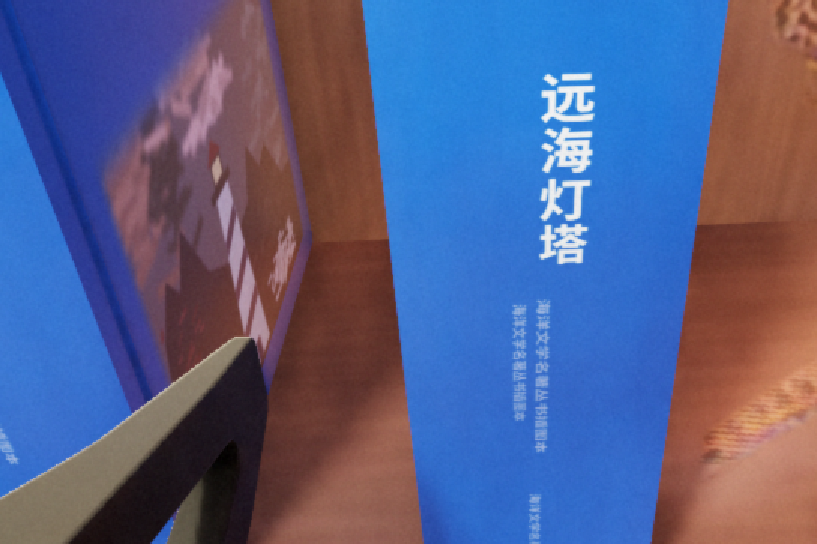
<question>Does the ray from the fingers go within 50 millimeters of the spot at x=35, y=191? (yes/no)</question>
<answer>no</answer>
